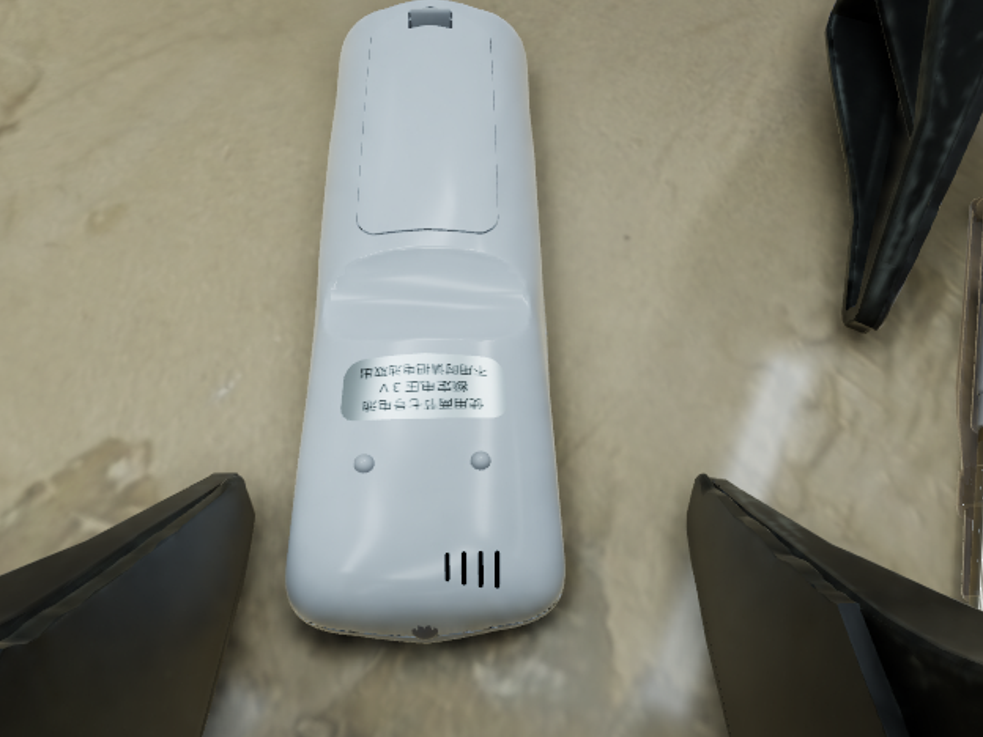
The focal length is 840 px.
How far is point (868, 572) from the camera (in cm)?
9.7
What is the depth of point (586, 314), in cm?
17.5
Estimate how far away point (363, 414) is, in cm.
13.8
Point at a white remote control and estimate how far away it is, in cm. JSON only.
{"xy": [377, 548], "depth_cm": 12.8}
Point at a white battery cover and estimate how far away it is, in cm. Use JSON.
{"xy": [430, 120], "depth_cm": 17.3}
